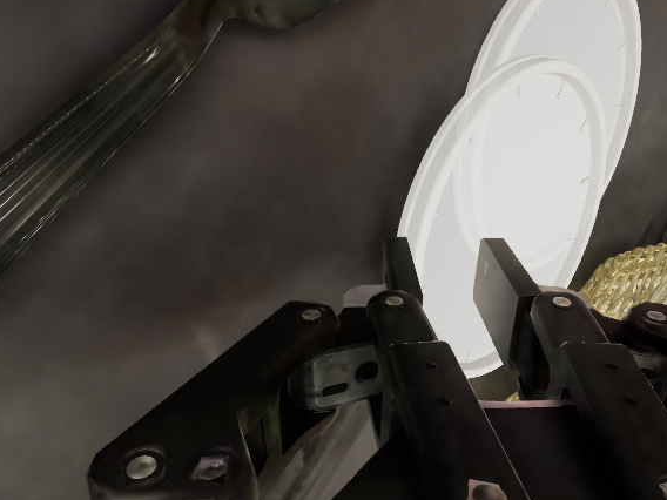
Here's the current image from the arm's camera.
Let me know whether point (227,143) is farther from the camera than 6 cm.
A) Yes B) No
A) Yes
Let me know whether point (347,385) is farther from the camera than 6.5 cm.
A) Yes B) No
A) Yes
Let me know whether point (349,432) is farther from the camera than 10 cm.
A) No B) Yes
B) Yes
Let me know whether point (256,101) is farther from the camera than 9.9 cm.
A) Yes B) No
A) Yes
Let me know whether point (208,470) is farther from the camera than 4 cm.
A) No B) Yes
B) Yes
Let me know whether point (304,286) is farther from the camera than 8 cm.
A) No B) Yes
B) Yes
